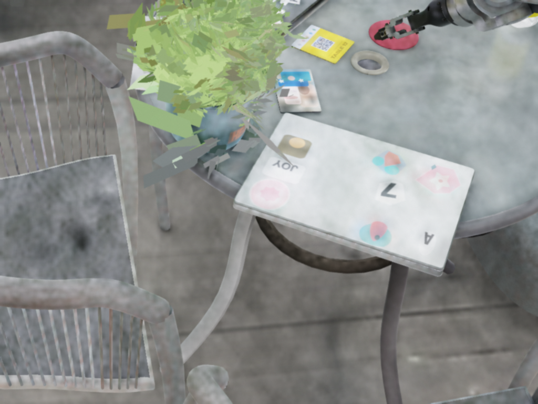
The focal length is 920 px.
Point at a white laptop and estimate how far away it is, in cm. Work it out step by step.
Location: (335, 183)
Edges: (258, 156), (458, 223)
Size in pixels = sqrt((458 - 258)^2 + (223 - 156)^2) = 211 px
Physical size: about 31.6 cm
Distance = focal length * physical size / size in pixels = 920 * 31.6 / 211 = 137.8 cm
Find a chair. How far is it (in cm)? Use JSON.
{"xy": [51, 227], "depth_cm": 172.2}
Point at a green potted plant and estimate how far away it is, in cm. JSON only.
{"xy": [227, 70], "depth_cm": 127.8}
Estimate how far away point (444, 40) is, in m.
1.708
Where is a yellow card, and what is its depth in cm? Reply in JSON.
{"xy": [333, 43], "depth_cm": 166.7}
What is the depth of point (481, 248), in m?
2.209
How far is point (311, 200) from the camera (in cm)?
135.8
